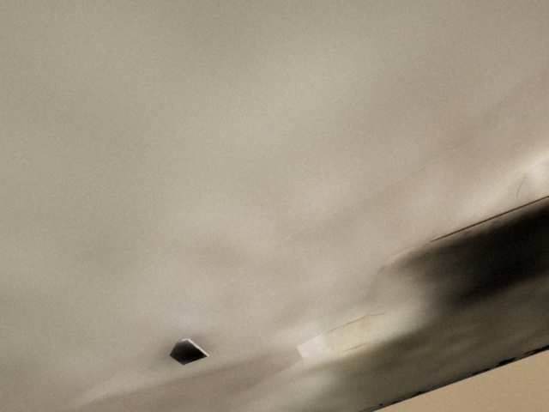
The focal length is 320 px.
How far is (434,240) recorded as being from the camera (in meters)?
0.674

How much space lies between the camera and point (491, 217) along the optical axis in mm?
665
